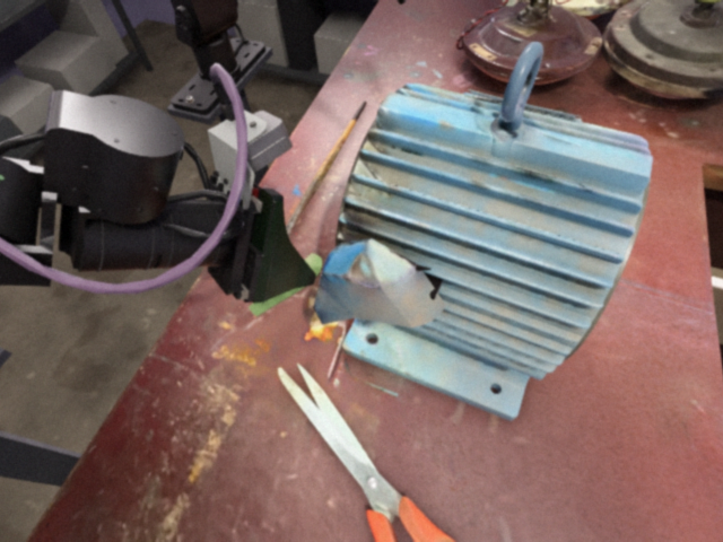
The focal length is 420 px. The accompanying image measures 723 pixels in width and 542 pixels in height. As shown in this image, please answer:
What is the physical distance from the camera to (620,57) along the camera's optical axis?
608 mm

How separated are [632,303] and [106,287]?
0.496m

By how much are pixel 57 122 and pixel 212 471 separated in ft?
1.023

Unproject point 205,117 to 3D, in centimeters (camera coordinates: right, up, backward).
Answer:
(-24.7, 24.1, -66.6)

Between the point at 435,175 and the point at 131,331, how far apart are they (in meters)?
1.685

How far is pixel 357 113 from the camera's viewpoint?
0.644 meters

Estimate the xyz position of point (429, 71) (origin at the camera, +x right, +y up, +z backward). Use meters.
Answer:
(0.115, 0.334, -0.707)

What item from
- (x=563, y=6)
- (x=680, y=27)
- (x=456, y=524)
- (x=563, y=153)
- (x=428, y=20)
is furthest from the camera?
(x=428, y=20)

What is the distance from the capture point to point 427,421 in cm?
40.5

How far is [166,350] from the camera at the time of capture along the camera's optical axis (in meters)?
0.457

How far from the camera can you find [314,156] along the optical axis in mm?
609

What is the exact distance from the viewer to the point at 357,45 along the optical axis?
2.488 ft

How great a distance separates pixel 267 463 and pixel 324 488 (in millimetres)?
59

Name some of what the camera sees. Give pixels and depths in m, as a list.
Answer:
- blue electric motor housing [515, 204]: 0.273 m
- brush [298, 210]: 0.539 m
- orange handled scissors [381, 491]: 0.367 m

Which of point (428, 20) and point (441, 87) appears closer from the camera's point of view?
point (441, 87)

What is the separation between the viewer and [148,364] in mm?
450

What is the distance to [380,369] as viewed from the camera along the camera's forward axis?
435 millimetres

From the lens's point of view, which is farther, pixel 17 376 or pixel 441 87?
pixel 17 376
